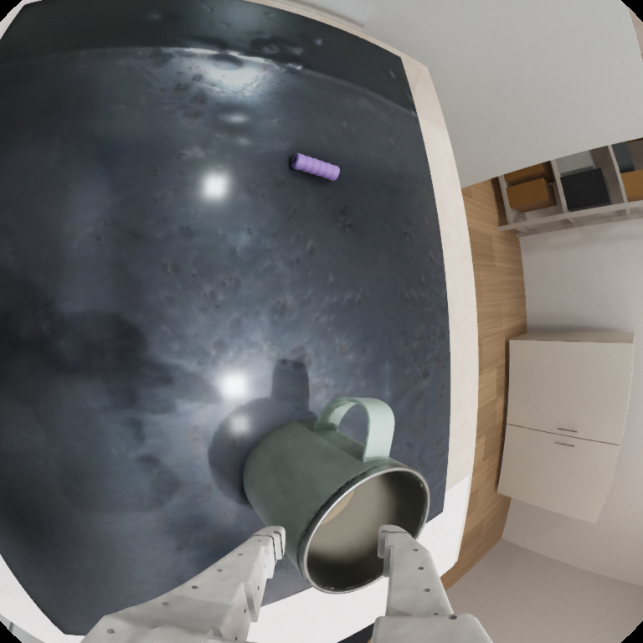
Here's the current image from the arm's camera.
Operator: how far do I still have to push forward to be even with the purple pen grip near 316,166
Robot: 10 centimetres
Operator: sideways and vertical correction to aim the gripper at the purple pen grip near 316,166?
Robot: 0 centimetres left and 21 centimetres up
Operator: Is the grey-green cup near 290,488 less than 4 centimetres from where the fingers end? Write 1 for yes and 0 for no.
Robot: 0
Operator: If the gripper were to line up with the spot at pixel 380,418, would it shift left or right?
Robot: right
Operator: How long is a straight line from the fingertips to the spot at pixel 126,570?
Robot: 19 centimetres
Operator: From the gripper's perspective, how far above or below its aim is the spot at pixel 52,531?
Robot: 7 centimetres down
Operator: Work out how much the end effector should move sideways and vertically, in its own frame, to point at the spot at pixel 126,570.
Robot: 15 centimetres left and 11 centimetres down
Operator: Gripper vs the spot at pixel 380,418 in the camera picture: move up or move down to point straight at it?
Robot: up
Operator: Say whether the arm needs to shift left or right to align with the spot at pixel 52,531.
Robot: left
